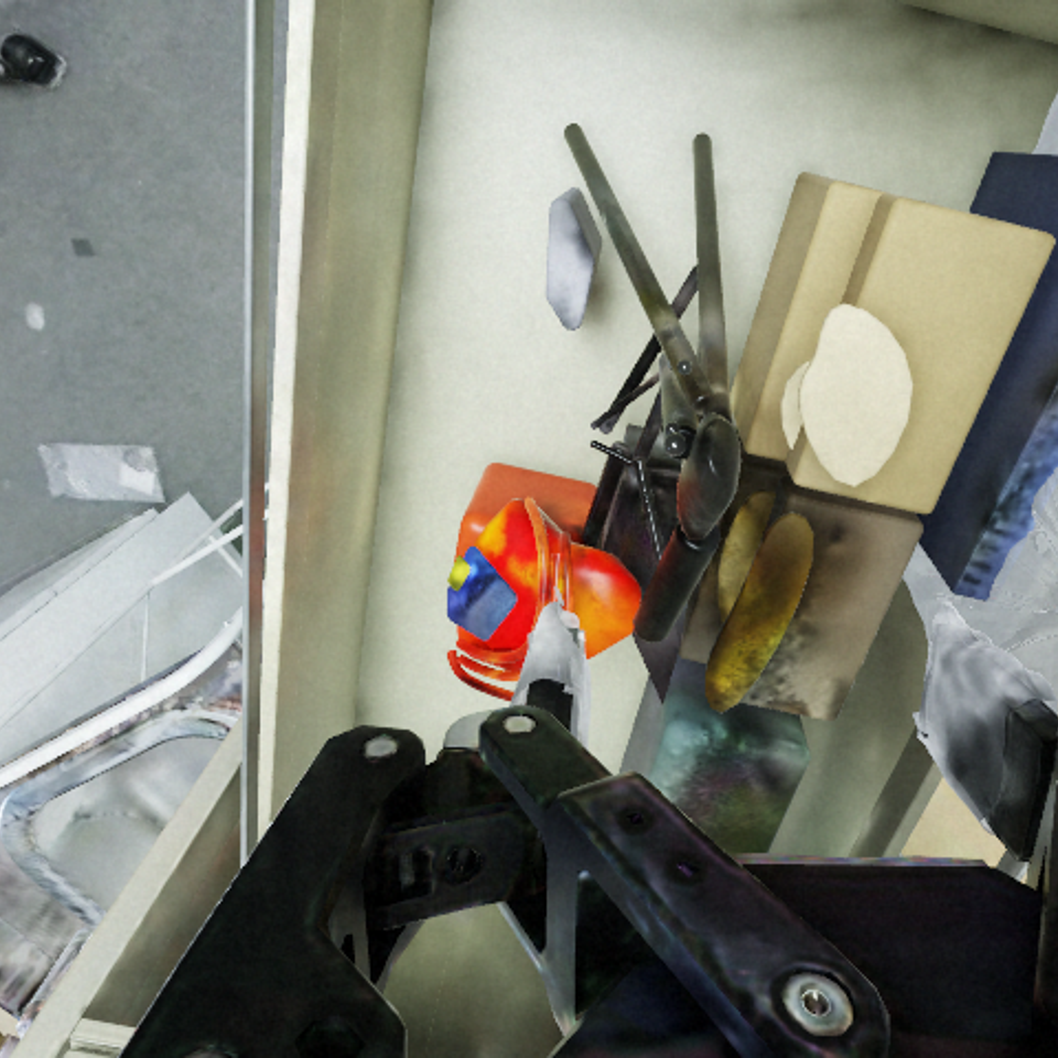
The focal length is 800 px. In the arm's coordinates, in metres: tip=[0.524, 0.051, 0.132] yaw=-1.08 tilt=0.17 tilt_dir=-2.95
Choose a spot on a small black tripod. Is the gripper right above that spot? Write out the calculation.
Small black tripod: at (706, 384)
Going straight down, the gripper lands at: (709, 485)
Gap right in the picture ≈ 0.001 m
Gap up in the picture ≈ 0.020 m
Picture right, in the arm's axes = (cos(yaw), sin(yaw)) = (cos(-1.08), sin(-1.08)) = (0.471, -0.882)
Picture up, in the arm's axes = (-sin(yaw), cos(yaw)) = (0.882, 0.471)
Move = gap right × picture right + gap up × picture up = 0.001 × (0.471, -0.882) + 0.020 × (0.882, 0.471) = (0.018, 0.009) m
New position = tip + move = (0.524, 0.051) + (0.018, 0.009) = (0.542, 0.060) m
Distance to move = √(0.018² + 0.009²) = 0.02012 m
Lined up (within 0.02 m)? 0.02012 ≥ 0.02, so no
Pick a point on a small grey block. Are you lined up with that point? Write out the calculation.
Small grey block: at (565, 214)
Going straight down, the gripper lands at: (709, 485)
Gap right in the picture ≈ -0.056 m
Gap up in the picture ≈ 0.064 m
Picture right, in the arm's axes = (cos(yaw), sin(yaw)) = (cos(-1.08), sin(-1.08)) = (0.471, -0.882)
Picture up, in the arm's axes = (-sin(yaw), cos(yaw)) = (0.882, 0.471)
Move = gap right × picture right + gap up × picture up = -0.056 × (0.471, -0.882) + 0.064 × (0.882, 0.471) = (0.030, 0.080) m
New position = tip + move = (0.524, 0.051) + (0.030, 0.080) = (0.554, 0.131) m
Distance to move = √(0.030² + 0.080²) = 0.085 m
Lined up (within 0.02 m)? 0.085 ≥ 0.02, so no
